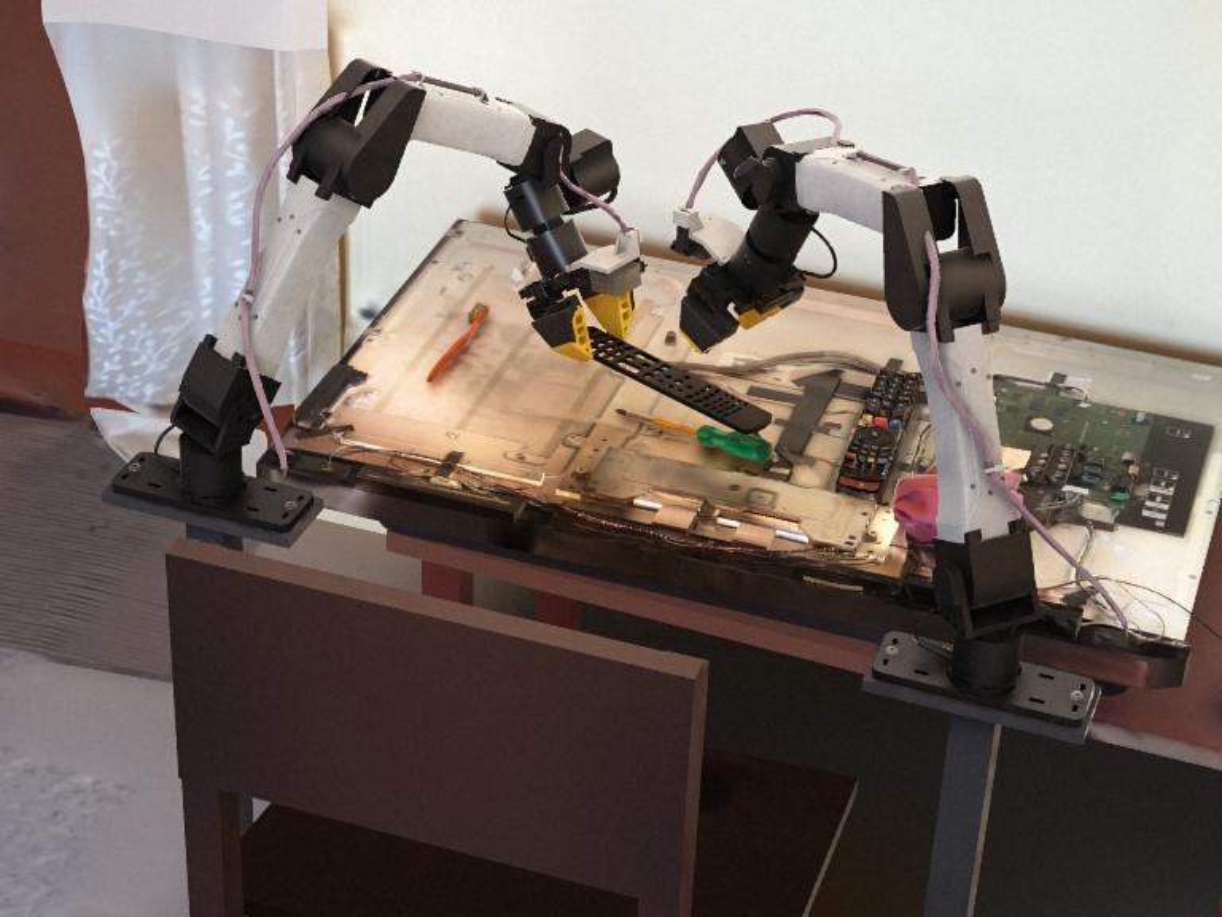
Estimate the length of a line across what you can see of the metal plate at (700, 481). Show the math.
True size ~ 29.1 cm
Edges: (595, 469), (866, 526)
Size in pixels = sqrt((866 - 595)**2 + (526 - 469)**2) = 277 px
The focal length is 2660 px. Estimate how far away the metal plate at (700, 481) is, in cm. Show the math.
Depth = focal length * true size / size in pixels = 2660 * 29.1 / 277 = 279.4 cm
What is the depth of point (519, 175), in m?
2.813
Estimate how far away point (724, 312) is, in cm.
268.2
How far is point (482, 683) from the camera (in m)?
2.084
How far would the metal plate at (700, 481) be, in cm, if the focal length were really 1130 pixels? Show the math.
Depth = focal length * true size / size in pixels = 1130 * 29.1 / 277 = 118.7 cm
